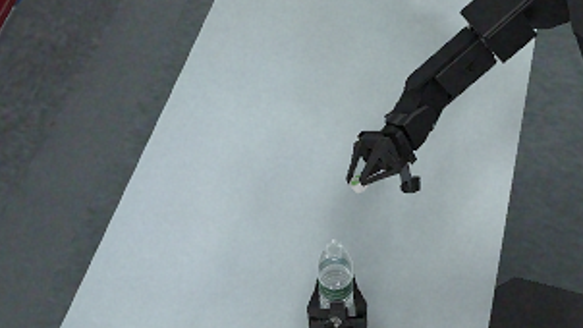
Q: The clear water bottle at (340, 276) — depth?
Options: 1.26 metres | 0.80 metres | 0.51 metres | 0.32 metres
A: 1.26 metres
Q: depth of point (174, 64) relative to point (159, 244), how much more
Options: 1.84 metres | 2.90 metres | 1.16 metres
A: 1.16 metres
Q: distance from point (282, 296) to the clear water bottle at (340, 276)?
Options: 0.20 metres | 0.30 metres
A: 0.20 metres
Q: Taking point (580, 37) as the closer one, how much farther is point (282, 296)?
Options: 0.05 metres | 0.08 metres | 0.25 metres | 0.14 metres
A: 0.25 metres
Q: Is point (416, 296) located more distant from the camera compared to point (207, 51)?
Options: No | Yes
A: No
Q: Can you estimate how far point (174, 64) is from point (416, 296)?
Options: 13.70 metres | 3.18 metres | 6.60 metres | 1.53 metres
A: 1.53 metres
